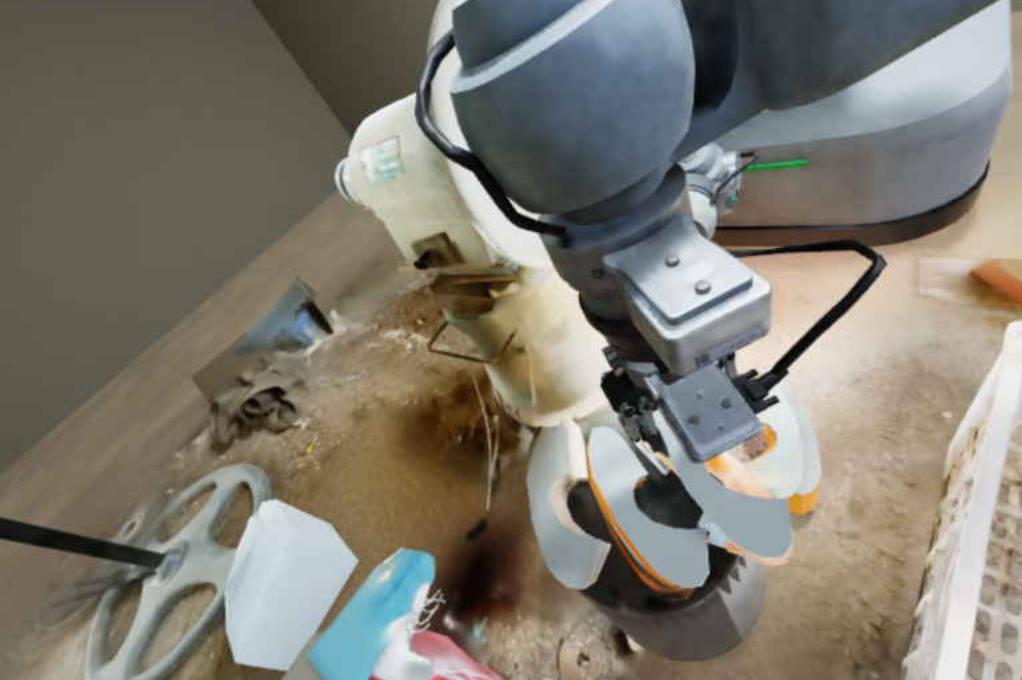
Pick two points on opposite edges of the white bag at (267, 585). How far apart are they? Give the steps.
True span ≈ 17.8 cm
Edges: (232, 568), (325, 614)
Apparent span = √((325 − 232)² + (614 − 568)²) = 104 px
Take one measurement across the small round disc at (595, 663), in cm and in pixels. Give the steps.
True span ≈ 7.0 cm
Edges: (559, 663), (615, 663)
Apparent span = 615 − 559 = 56 px
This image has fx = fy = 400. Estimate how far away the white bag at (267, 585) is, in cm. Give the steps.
Distance = focal length × true span ÷ apparent span = 400 × 17.8 ÷ 104 = 68.5 cm
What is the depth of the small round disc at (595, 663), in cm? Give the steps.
Distance = focal length × true span ÷ apparent span = 400 × 7.0 ÷ 56 = 50.0 cm
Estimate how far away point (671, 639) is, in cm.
38.2
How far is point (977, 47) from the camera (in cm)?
55.6
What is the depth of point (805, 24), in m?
0.14
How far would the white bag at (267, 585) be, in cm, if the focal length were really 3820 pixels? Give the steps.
Distance = focal length × true span ÷ apparent span = 3820 × 17.8 ÷ 104 = 653.8 cm
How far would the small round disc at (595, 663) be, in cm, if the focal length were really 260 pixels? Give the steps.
Distance = focal length × true span ÷ apparent span = 260 × 7.0 ÷ 56 = 32.5 cm
